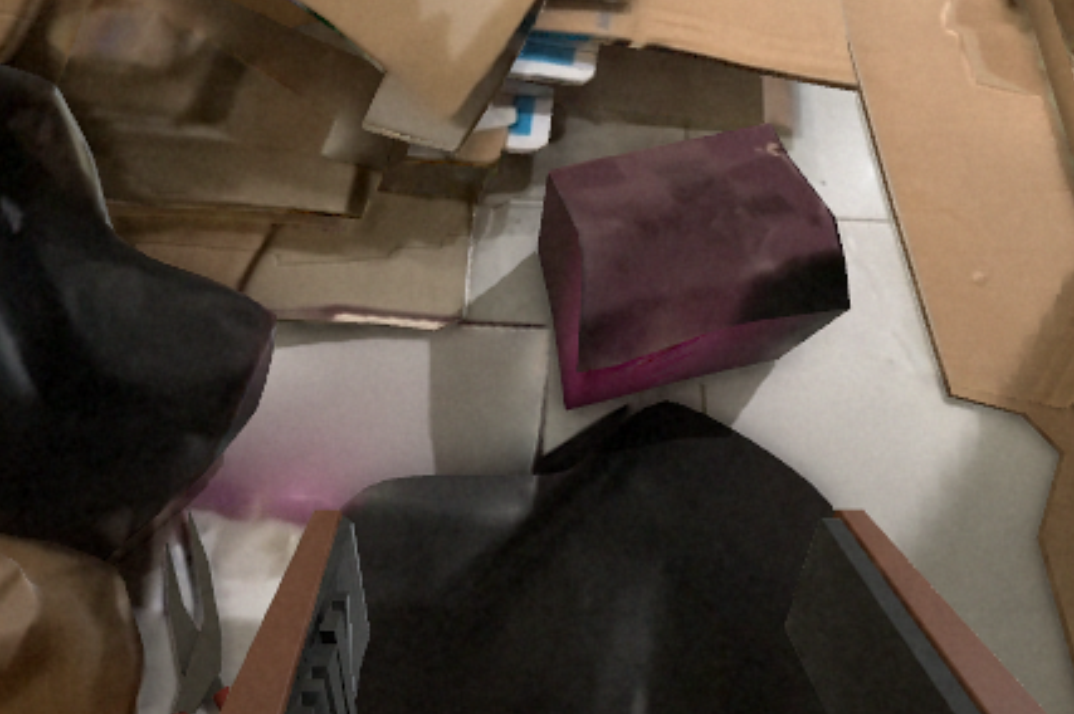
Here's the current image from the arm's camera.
**Question:** Measure the width of the dark purple box at pixel (700, 282) from the image. (in mm)
**Answer:** About 155 mm.

**Question:** what depth is the dark purple box at pixel (700, 282) at
(in mm)
**Answer:** About 321 mm.

